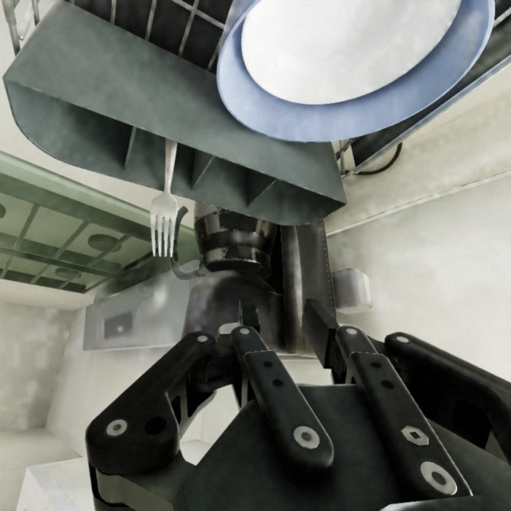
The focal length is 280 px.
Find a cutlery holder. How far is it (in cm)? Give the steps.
Location: (85, 116)
Edge pixels: (15, 57), (331, 213)
Span in the image = √((331 − 15)² + (213 − 57)²) = 352 px
Physical span ≈ 31.8 cm
Distance from the camera = focal length × physical span ÷ span in the image = 280 × 31.8 ÷ 352 = 25.3 cm
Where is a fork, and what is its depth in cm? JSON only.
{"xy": [168, 206], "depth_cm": 29.2}
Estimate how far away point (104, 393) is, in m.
1.07
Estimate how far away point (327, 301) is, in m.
0.39
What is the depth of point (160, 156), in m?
0.29
